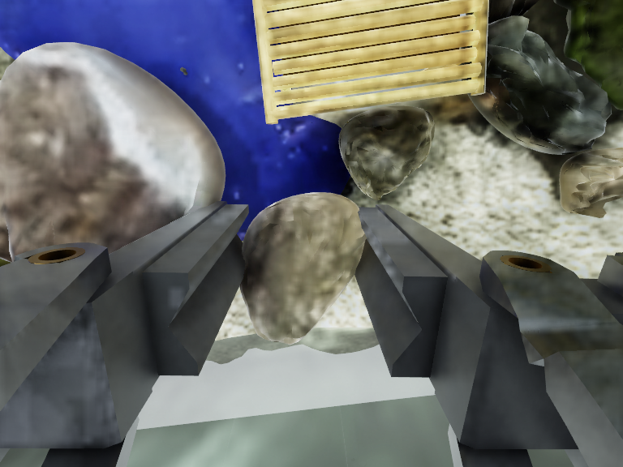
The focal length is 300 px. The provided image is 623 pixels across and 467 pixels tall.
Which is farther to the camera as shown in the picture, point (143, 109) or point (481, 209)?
point (481, 209)

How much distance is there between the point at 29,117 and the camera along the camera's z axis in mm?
77

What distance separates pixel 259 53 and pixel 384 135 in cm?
4.9

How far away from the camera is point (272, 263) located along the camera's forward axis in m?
0.10

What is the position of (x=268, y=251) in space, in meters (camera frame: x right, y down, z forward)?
(-0.013, 0.006, 0.094)

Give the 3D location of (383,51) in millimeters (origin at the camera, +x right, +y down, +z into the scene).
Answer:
(17, -43, 71)

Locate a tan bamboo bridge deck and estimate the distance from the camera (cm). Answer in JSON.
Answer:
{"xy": [371, 37], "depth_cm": 7.0}

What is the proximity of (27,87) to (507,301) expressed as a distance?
0.380ft

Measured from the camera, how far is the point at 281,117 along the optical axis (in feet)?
0.25

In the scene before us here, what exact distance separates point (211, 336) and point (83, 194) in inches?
2.16

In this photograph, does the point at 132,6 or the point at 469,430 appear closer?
the point at 469,430

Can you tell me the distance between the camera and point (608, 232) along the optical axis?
0.346ft

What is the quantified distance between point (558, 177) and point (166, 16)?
154 millimetres

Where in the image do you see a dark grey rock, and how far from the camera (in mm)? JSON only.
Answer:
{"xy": [553, 113], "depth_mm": 88}

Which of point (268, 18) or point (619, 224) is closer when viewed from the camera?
point (268, 18)

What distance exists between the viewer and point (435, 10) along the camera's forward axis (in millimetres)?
68

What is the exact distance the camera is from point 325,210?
9.1cm

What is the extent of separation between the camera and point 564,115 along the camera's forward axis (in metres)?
0.09

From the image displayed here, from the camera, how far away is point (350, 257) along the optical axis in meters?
0.10
